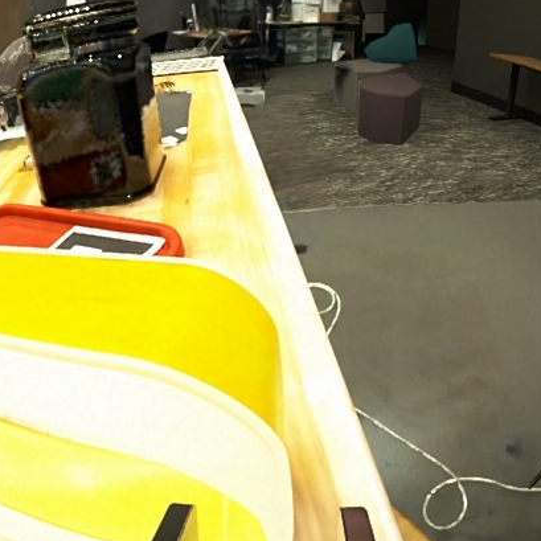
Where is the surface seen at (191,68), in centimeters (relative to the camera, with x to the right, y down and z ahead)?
(-19.1, -47.0, 88.4)

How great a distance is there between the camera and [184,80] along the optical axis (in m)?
0.80

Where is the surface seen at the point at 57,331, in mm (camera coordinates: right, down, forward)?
(-46, 14, 82)

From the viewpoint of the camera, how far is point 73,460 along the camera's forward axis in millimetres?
164

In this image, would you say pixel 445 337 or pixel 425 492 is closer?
pixel 425 492

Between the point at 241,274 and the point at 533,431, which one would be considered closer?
the point at 241,274

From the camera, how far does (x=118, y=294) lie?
9.6cm

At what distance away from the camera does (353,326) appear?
5.231 feet

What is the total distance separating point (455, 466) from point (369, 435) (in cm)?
28.7

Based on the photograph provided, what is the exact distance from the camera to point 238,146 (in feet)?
1.51

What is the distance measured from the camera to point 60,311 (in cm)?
8.9

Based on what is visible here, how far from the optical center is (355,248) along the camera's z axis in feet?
6.65

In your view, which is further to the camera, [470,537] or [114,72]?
[470,537]

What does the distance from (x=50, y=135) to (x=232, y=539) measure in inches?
12.86

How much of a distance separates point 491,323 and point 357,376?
2.104 feet

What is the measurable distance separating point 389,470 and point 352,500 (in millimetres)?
1112

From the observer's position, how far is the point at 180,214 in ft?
1.11
